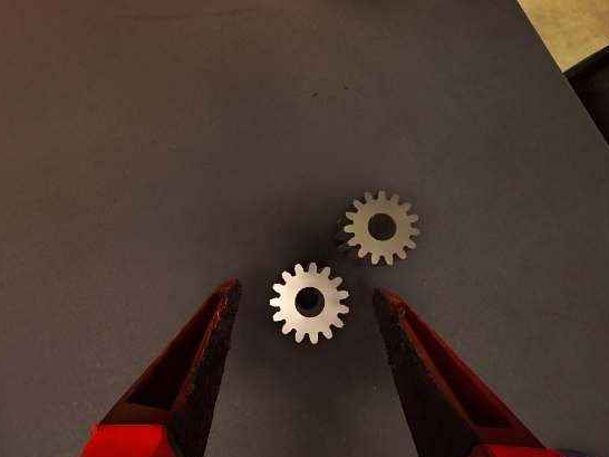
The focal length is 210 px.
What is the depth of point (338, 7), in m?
0.16
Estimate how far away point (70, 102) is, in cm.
15.2
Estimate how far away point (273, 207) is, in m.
0.14
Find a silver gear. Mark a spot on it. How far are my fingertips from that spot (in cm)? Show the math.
Where the fingertips would meet: at (309, 295), depth ≈ 10.3 cm
Silver gear: at (359, 243), depth ≈ 11.3 cm
Ahead = object depth − fingertip depth = 11.3 − 10.3 = 1.0 cm
Right of the fingertips ≈ 2.8 cm
Down from the fingertips ≈ -2.5 cm
Straight-line distance = √(ahead² + right² + down²) = √(1.0² + 2.8² + (-2.5)²) = 3.9 cm
